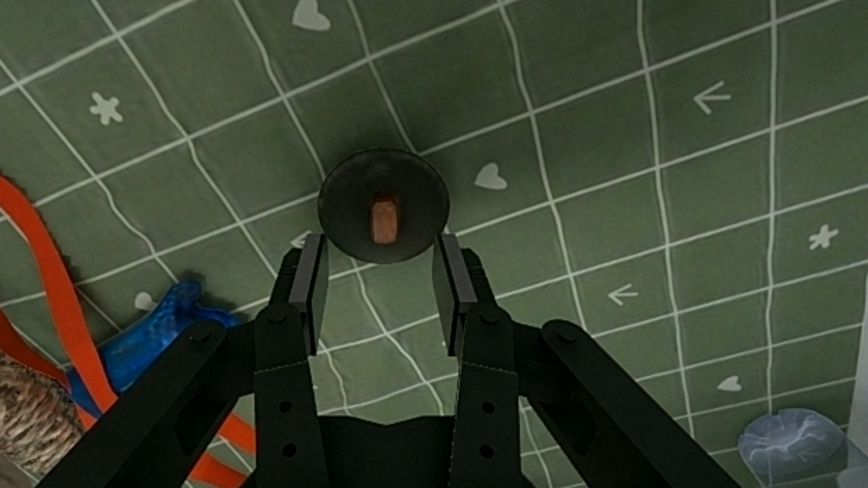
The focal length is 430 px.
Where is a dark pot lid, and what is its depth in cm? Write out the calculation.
Pixel: (359, 216)
Opposite edges: (317, 205), (450, 205)
Span in the image = 450 - 317 = 133 px
Physical span: about 5.8 cm
Depth = focal length * physical span / span in the image = 430 * 5.8 / 133 = 18.8 cm
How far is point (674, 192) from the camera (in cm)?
20.2
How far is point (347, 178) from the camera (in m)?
0.181
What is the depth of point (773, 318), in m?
0.239
